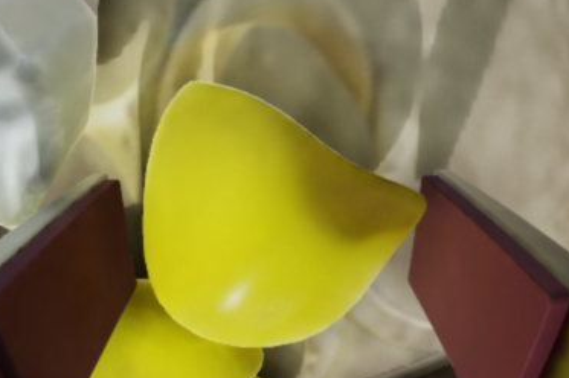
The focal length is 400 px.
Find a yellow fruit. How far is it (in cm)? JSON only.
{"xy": [220, 162], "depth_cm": 4.9}
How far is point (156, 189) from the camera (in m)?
0.06
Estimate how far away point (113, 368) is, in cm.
7.6
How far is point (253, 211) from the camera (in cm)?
4.8
